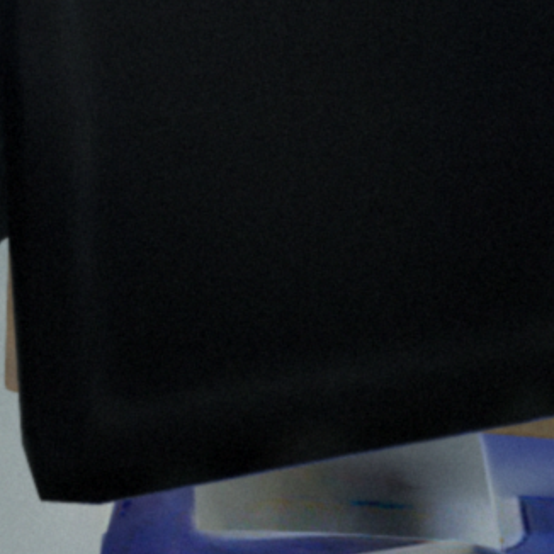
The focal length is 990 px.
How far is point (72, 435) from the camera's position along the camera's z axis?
101 millimetres

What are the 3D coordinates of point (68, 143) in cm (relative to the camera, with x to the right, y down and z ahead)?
(-2.0, -1.3, 9.4)

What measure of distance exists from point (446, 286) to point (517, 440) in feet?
2.769

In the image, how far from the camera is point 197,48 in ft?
0.302

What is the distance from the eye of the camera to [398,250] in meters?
0.095

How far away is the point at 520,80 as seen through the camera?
9.2 centimetres

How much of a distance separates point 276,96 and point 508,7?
0.076ft

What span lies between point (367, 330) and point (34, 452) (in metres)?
0.036

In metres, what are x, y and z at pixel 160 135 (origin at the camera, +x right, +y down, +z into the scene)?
(-0.011, -0.014, 0.094)

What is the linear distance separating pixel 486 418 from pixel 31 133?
53mm

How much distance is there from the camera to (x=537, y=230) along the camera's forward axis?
0.094 m

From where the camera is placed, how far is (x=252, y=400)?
0.099 meters

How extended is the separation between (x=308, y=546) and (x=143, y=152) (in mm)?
617

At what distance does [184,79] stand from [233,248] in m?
0.017

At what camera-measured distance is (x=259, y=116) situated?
0.093 m

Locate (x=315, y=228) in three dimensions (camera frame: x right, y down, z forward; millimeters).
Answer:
(4, -5, 95)

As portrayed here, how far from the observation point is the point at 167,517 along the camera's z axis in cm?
71.7

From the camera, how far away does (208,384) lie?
0.099 m
